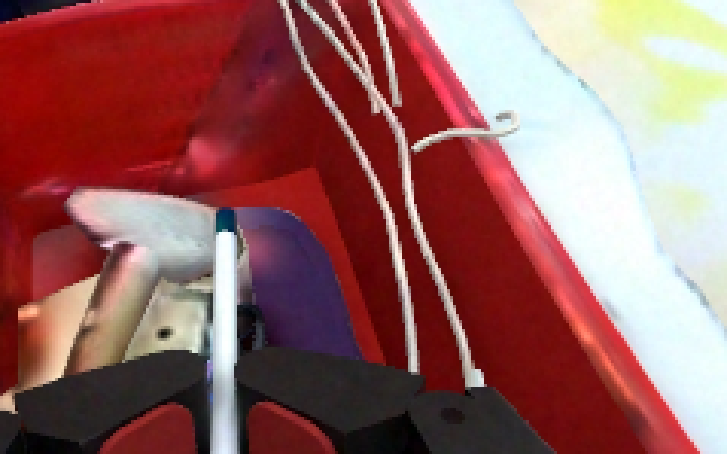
What distance is pixel x=427, y=193 from the camera at? Use millimetres. Reply in plain English.

The camera is separated from pixel x=427, y=193 by 260 millimeters.

nearer the camera? pixel x=719, y=211 or pixel x=381, y=358
Reply in plain English.

Looking at pixel x=719, y=211 and pixel x=381, y=358, what sits nearer the lens is pixel x=719, y=211.

I need the actual distance from pixel x=357, y=7 to pixel x=299, y=13, not the on-screen one. Use millimetres. Reply in plain English.

The segment joining pixel x=357, y=7 and pixel x=299, y=13 has a length of 38 millimeters.

